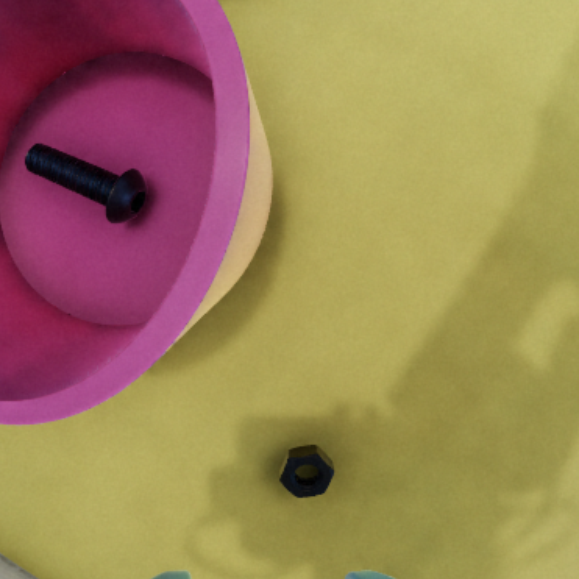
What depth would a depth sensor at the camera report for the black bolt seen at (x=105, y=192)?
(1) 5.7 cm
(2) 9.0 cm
2
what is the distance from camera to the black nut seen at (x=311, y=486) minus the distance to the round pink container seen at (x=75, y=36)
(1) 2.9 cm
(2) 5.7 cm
1
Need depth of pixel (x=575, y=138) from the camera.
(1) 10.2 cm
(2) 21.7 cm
1
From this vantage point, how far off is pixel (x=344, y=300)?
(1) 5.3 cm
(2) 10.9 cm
2
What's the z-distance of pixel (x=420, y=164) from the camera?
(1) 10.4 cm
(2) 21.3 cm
1
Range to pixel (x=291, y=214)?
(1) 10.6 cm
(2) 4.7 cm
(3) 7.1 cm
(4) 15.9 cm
1
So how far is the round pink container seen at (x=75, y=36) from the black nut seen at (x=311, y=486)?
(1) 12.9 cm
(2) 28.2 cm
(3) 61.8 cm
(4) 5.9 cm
1
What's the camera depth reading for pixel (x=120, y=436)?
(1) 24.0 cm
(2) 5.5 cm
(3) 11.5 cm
3
